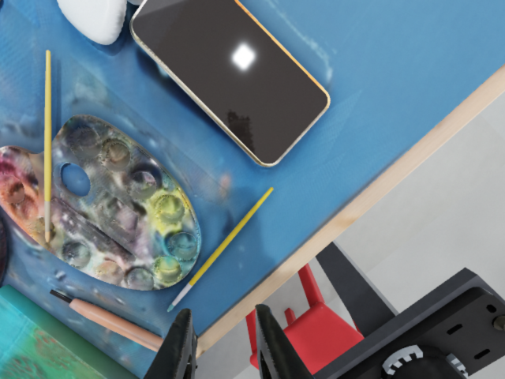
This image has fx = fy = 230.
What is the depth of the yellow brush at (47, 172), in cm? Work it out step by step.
Physical span ≈ 17.0 cm
Edge pixels: (47, 49), (47, 242)
Span in pixels = 242 - 49 = 193 px
Depth = focal length × physical span / span in pixels = 230 × 17.0 / 193 = 20.3 cm
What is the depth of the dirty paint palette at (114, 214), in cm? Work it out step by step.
Physical span ≈ 17.7 cm
Edge pixels: (37, 152), (188, 273)
Span in pixels = √((188 - 37)² + (273 - 152)²) = 193 px
Depth = focal length × physical span / span in pixels = 230 × 17.7 / 193 = 21.1 cm
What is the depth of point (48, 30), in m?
0.188
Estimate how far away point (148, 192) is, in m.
0.212
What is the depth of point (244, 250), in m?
0.222
